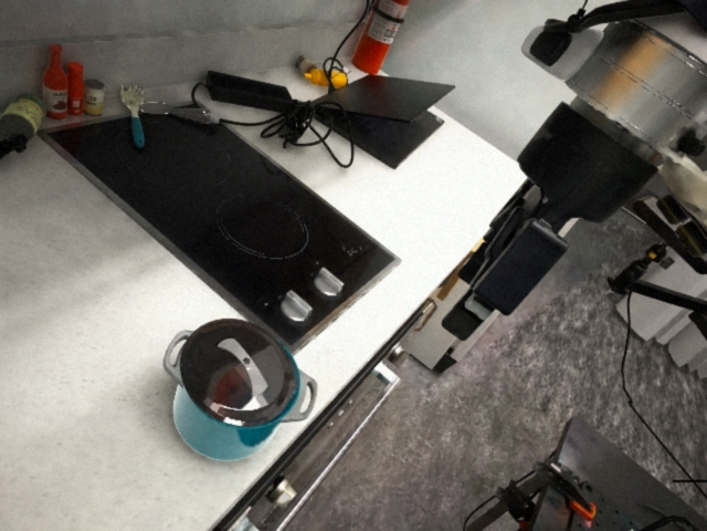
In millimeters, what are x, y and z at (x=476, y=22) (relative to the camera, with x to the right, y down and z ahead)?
(327, -644, 1345)

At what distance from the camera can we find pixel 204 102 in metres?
0.96

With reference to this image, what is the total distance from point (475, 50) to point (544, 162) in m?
1.19

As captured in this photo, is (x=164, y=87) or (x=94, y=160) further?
(x=164, y=87)

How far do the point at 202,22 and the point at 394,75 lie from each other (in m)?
0.72

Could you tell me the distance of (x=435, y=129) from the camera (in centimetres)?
126.4

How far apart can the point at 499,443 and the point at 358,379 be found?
4.006ft

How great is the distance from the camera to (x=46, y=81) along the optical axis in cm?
72.0

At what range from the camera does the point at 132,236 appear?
0.66 m

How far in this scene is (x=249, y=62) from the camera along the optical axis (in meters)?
1.09

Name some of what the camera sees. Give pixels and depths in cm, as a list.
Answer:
- tall red bottle [53, 95]: 73.3 cm
- blue pot [189, 425]: 46.6 cm
- bundled black cable [295, 134]: 95.6 cm
- fire extinguisher [369, 58]: 137.1 cm

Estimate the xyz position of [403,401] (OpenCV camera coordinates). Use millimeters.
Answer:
(177, 477, 1788)

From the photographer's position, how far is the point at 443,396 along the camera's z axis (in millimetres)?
1875

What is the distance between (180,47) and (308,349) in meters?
0.62

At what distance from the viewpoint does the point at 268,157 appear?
906 mm

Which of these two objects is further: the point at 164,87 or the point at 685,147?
the point at 164,87

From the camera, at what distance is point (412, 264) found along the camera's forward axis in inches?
33.62

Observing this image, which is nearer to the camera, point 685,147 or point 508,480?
point 685,147
